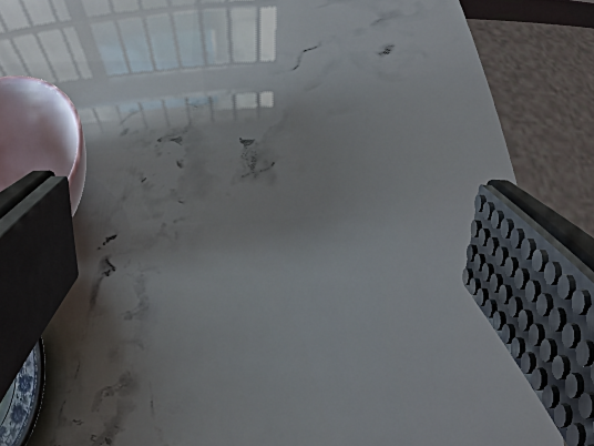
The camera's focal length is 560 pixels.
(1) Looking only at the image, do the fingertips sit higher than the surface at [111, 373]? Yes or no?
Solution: yes
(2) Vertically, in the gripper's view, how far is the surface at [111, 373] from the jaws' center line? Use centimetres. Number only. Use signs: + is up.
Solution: -19.7
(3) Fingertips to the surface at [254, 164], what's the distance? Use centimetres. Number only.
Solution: 34.1
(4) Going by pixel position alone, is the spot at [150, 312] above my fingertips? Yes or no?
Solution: no
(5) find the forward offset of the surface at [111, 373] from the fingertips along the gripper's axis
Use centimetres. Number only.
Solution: 21.0
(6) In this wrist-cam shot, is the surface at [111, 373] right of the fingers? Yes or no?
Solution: no
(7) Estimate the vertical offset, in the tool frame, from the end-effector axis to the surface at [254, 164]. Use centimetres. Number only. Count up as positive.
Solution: -7.9
